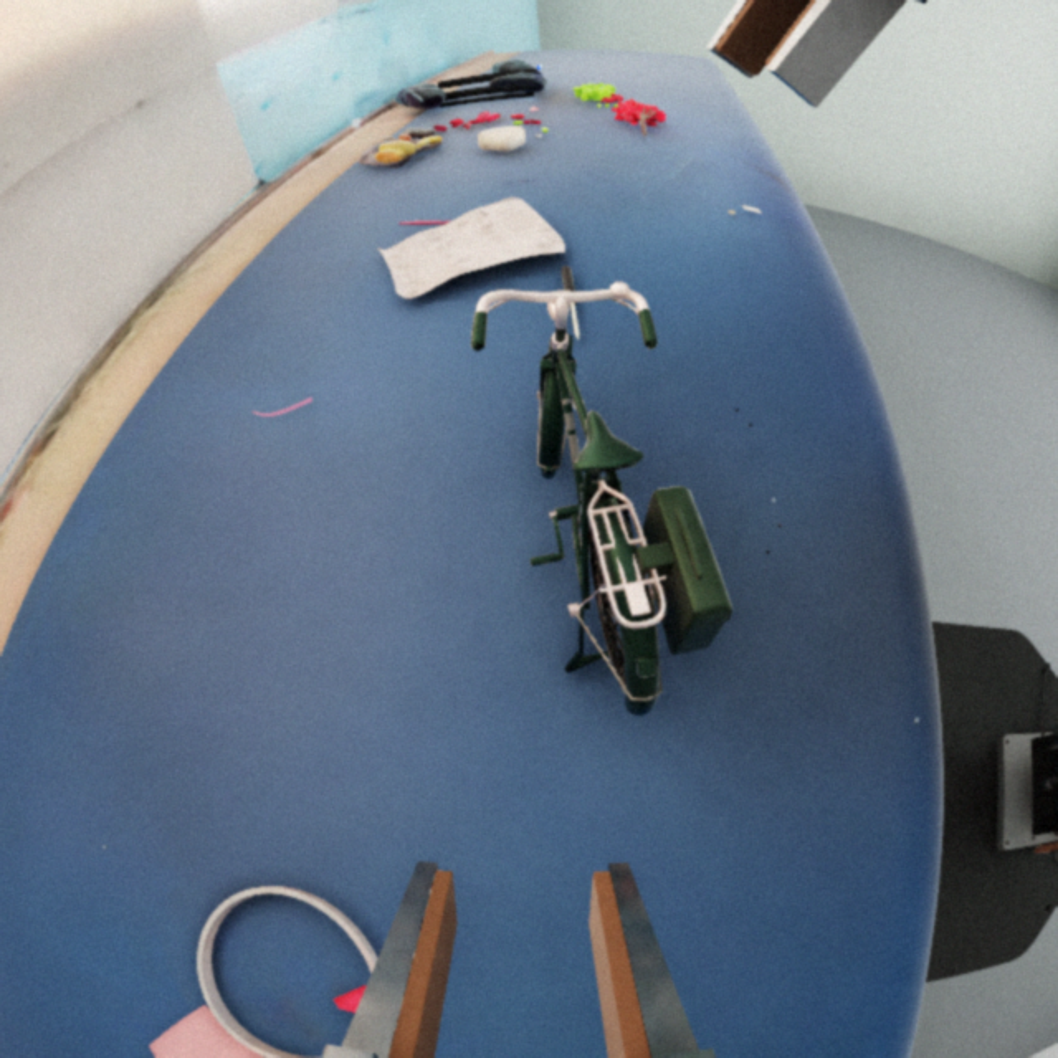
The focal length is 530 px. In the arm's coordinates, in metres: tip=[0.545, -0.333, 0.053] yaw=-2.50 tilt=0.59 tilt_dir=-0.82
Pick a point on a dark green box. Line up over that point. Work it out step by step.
Dark green box: at (686, 589)
Going straight down, the gripper lands at: (546, 862)
Error right in the image ≈ 0.042 m
Error up in the image ≈ 0.072 m
Image right, in the arm's axes = (cos(yaw), sin(yaw)) = (cos(-2.50), sin(-2.50)) = (-0.801, -0.598)
Image up, in the arm's axes = (-sin(yaw), cos(yaw)) = (0.598, -0.801)
Move = error right × image right + error up × image up = 0.042 × (-0.801, -0.598) + 0.072 × (0.598, -0.801) = (0.009, -0.083) m
Goal = tip + move = (0.545, -0.333) + (0.009, -0.083) = (0.554, -0.416) m
Distance to move = √(0.009² + (-0.083)²) = 0.083 m
Lined up before the move (within 0.02 m)? 0.083 ≥ 0.02, so no
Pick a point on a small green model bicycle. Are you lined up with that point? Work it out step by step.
Small green model bicycle: at (633, 676)
Going straight down, the gripper lands at: (546, 862)
Error right in the image ≈ 0.028 m
Error up in the image ≈ 0.056 m
Image right, in the arm's axes = (cos(yaw), sin(yaw)) = (cos(-2.50), sin(-2.50)) = (-0.801, -0.598)
Image up, in the arm's axes = (-sin(yaw), cos(yaw)) = (0.598, -0.801)
Move = error right × image right + error up × image up = 0.028 × (-0.801, -0.598) + 0.056 × (0.598, -0.801) = (0.011, -0.062) m
Goal = tip + move = (0.545, -0.333) + (0.011, -0.062) = (0.556, -0.395) m
Distance to move = √(0.011² + (-0.062)²) = 0.063 m
Lined up (within 0.02 m)? 0.063 ≥ 0.02, so no
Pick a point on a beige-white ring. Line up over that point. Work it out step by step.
Beige-white ring: at (364, 946)
Going straight down, the gripper lands at: (546, 862)
Error right in the image ≈ -0.067 m
Error up in the image ≈ -0.038 m
Image right, in the arm's axes = (cos(yaw), sin(yaw)) = (cos(-2.50), sin(-2.50)) = (-0.801, -0.598)
Image up, in the arm's axes = (-sin(yaw), cos(yaw)) = (0.598, -0.801)
Move = error right × image right + error up × image up = -0.067 × (-0.801, -0.598) + (-0.038) × (0.598, -0.801) = (0.031, 0.071) m
Goal = tip + move = (0.545, -0.333) + (0.031, 0.071) = (0.576, -0.262) m
Distance to move = √(0.031² + 0.071²) = 0.077 m
Lined up before the move (within 0.02 m)? 0.077 ≥ 0.02, so no
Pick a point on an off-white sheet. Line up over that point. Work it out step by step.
Off-white sheet: at (448, 252)
Going straight down, the gripper lands at: (546, 862)
Error right in the image ≈ -0.068 m
Error up in the image ≈ 0.399 m
Image right, in the arm's axes = (cos(yaw), sin(yaw)) = (cos(-2.50), sin(-2.50)) = (-0.801, -0.598)
Image up, in the arm's axes = (-sin(yaw), cos(yaw)) = (0.598, -0.801)
Move = error right × image right + error up × image up = -0.068 × (-0.801, -0.598) + 0.399 × (0.598, -0.801) = (0.293, -0.279) m
Goal = tip + move = (0.545, -0.333) + (0.293, -0.279) = (0.838, -0.612) m
Distance to move = √(0.293² + (-0.279)²) = 0.405 m
Lined up before the move (within 0.02 m)? 0.405 ≥ 0.02, so no
